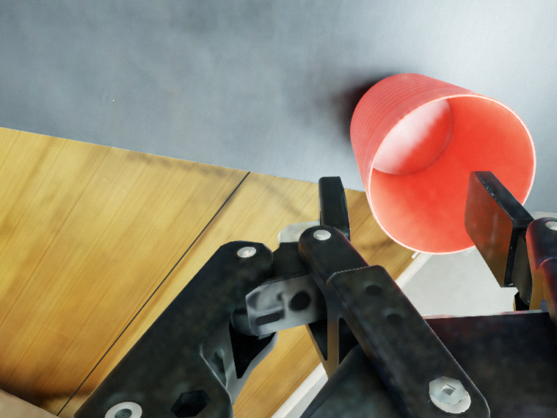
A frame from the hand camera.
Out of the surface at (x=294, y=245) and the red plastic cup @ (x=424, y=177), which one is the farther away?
the red plastic cup @ (x=424, y=177)
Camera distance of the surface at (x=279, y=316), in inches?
4.7 in
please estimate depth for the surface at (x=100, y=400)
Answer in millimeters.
80 mm
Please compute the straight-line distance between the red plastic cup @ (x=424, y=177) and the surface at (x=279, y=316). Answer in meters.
0.195 m
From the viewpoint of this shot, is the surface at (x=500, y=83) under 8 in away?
no
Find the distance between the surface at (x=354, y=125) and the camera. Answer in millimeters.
266 mm
